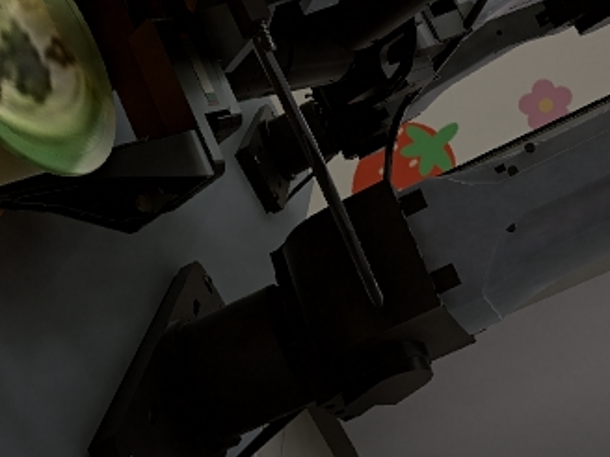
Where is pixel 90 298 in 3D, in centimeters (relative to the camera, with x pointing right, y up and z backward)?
(-10.4, -3.4, -42.4)

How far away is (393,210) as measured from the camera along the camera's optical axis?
392 mm

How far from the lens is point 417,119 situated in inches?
43.83

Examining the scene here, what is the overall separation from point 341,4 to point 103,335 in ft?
0.63

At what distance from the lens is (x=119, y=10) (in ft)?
1.20

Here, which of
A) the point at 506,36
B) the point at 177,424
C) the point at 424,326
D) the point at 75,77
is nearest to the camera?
the point at 75,77

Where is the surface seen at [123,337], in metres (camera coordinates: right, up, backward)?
(-0.091, -0.054, -0.440)

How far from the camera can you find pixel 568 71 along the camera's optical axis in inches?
42.57

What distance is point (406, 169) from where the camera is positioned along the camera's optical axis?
1.14 metres

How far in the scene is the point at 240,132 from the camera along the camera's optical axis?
0.86 meters

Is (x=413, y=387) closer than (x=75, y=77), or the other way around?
(x=75, y=77)

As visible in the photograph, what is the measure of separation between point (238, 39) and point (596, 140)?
0.510ft

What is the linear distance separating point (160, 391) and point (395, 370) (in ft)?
0.37

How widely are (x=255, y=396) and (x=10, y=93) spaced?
0.20 metres

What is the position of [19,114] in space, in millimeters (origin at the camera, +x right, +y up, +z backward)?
(-92, 37, -275)

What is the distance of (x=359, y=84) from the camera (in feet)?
1.53

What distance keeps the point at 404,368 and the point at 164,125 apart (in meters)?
0.15

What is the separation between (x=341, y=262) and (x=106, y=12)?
152 mm

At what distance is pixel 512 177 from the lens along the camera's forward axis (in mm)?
379

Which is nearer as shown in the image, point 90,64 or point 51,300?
point 90,64

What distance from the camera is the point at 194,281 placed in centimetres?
51.7

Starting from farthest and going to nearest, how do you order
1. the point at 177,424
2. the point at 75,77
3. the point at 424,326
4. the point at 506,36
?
1. the point at 506,36
2. the point at 177,424
3. the point at 424,326
4. the point at 75,77
